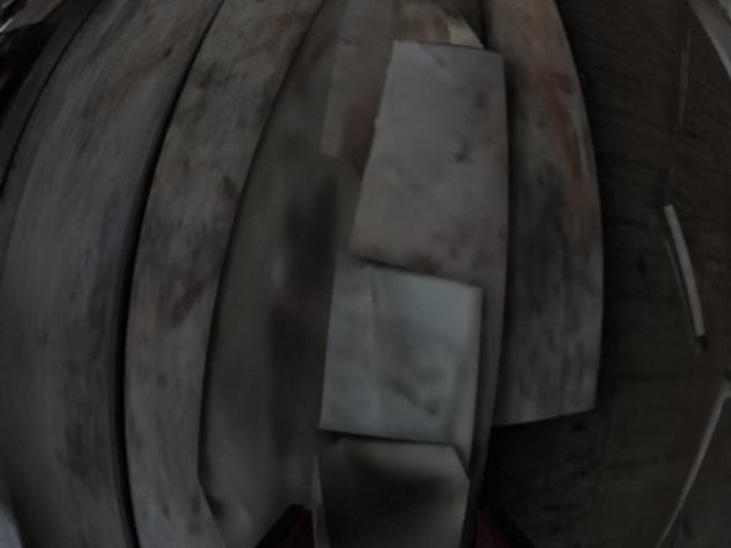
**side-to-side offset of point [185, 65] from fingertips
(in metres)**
0.117 metres left

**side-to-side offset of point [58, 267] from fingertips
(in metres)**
0.181 metres left

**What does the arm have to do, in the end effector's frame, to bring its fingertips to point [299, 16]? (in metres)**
0.052 metres left, 0.235 metres up, 0.012 metres forward

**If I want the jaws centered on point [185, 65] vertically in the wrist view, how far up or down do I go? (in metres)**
0.213 metres up

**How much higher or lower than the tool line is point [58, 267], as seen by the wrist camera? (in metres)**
0.099 metres up

